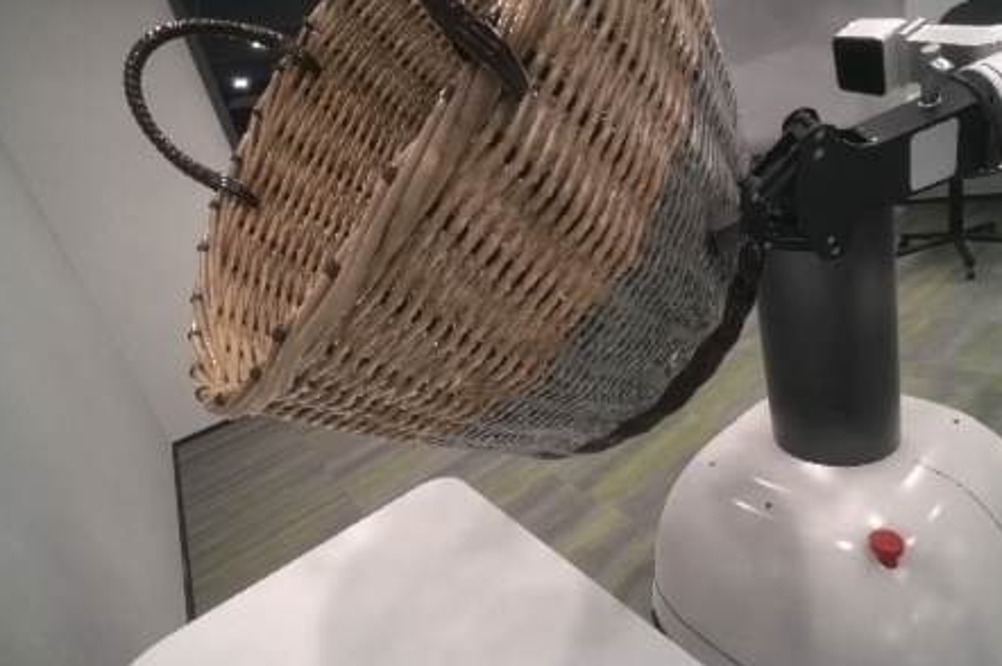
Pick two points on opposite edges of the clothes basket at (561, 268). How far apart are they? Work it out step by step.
Physical size ≈ 39.3 cm
Edge pixels: (192, 180), (724, 58)
Size in the image = √((724 − 192)² + (180 − 58)²) = 546 px
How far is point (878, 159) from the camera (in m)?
0.276
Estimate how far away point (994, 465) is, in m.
0.687
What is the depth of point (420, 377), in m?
0.256
